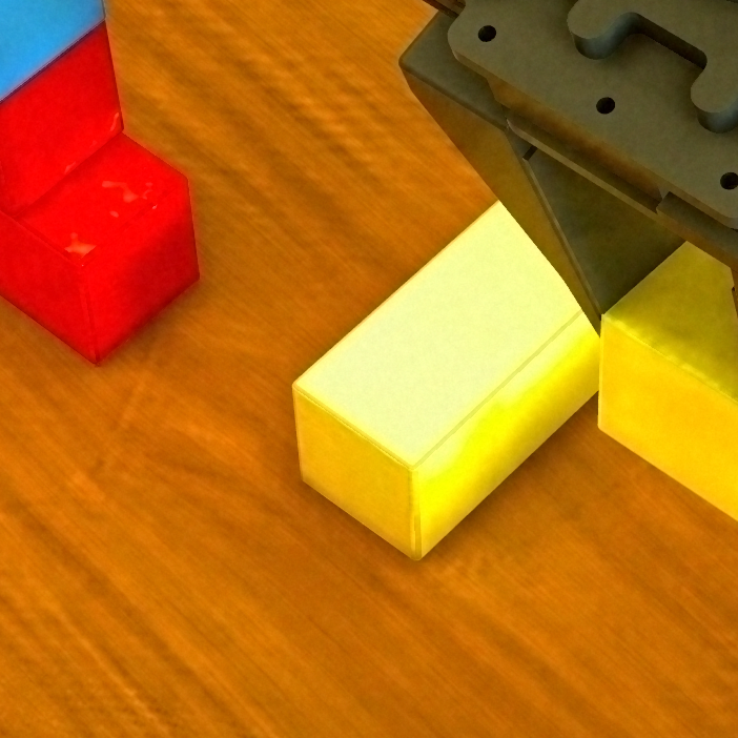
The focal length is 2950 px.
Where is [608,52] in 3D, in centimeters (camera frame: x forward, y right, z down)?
(38.1, 3.1, -4.1)

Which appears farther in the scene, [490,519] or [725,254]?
[490,519]

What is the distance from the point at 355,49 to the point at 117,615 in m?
0.144

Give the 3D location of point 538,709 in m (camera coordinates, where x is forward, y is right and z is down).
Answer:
(0.509, 0.029, 0.059)

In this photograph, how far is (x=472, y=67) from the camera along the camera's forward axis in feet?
1.275

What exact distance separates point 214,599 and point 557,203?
135 mm

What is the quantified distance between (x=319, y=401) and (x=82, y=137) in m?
0.072

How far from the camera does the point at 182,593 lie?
1.728 ft

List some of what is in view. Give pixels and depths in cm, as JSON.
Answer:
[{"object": "red rectangular block", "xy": [59, 271], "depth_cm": 54.3}]

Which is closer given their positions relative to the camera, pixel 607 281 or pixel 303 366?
pixel 607 281

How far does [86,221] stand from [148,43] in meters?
0.080

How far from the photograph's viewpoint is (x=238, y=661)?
1.698ft

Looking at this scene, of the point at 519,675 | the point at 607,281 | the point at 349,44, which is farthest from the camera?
the point at 349,44

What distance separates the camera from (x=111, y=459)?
54.6 cm

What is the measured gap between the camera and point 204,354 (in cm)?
56.0

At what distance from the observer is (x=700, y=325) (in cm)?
44.7

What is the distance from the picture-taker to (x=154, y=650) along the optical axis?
52.0cm

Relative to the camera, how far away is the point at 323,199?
0.583 m
